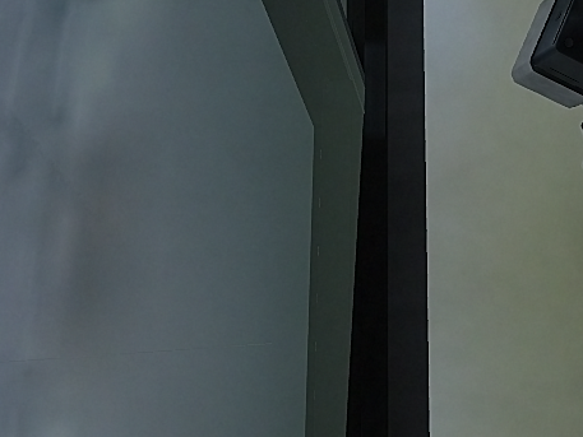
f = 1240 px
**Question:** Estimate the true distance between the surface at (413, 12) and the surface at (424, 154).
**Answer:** 0.25 m

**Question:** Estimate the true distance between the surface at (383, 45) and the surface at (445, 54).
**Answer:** 0.91 m

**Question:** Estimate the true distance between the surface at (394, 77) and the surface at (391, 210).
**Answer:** 0.22 m

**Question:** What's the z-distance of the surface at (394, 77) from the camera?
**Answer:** 1.83 m

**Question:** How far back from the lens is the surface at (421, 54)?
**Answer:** 1.84 m

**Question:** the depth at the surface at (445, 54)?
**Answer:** 0.94 m

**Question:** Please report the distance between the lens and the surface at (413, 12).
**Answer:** 1.88 m

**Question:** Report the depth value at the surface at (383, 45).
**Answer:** 1.84 m

